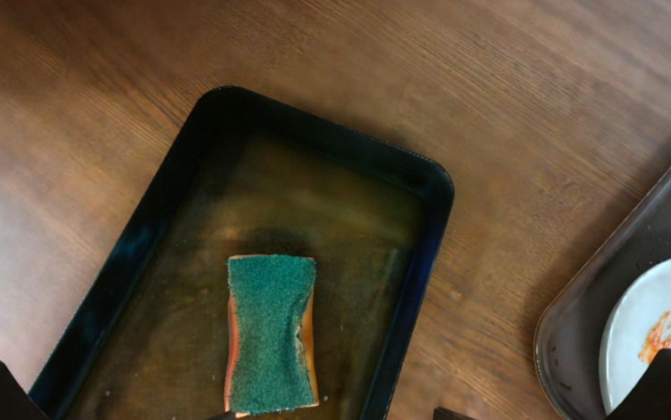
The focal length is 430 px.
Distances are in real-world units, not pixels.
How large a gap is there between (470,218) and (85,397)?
0.932 ft

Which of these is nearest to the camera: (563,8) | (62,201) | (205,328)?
(205,328)

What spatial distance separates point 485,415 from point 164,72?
0.347 metres

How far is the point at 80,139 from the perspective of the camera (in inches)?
12.66

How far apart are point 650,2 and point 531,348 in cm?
35.9

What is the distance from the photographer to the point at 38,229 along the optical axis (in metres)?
0.298

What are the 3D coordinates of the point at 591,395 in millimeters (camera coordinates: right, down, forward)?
(173, 125, 288)

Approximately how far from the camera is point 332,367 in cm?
27.7

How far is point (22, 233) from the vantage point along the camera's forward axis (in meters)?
0.296

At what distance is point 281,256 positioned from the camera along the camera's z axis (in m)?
0.271

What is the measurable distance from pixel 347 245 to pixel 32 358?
0.706ft

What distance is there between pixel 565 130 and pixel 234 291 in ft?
0.968

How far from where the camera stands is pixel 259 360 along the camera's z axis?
25.3 centimetres

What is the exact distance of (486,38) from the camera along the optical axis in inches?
15.04

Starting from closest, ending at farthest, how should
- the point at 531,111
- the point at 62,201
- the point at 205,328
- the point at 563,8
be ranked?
the point at 205,328, the point at 62,201, the point at 531,111, the point at 563,8

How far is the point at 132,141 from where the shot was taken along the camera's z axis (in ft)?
1.064

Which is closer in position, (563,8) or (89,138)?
(89,138)

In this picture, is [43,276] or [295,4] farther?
[295,4]

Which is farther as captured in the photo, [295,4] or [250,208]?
[295,4]

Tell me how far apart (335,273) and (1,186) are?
9.68 inches

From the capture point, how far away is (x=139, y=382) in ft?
0.870

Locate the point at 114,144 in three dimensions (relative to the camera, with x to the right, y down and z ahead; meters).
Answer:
(-0.166, -0.050, 0.322)

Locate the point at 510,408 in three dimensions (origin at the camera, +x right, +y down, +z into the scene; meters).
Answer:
(0.116, 0.132, 0.284)
